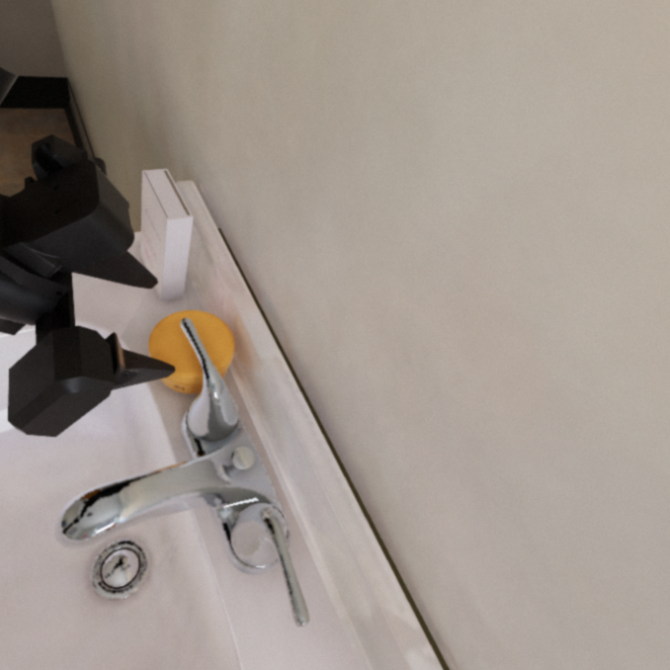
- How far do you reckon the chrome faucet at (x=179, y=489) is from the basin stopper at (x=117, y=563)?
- about 207 millimetres
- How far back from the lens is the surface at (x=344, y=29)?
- about 209 millimetres
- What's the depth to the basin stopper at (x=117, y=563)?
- about 412 millimetres
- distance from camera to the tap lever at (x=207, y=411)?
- about 329 millimetres
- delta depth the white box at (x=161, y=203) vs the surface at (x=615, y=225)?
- about 245 millimetres
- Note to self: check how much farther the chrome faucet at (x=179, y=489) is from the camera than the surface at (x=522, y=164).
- about 133 millimetres
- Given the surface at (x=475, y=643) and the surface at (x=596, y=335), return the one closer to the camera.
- the surface at (x=596, y=335)
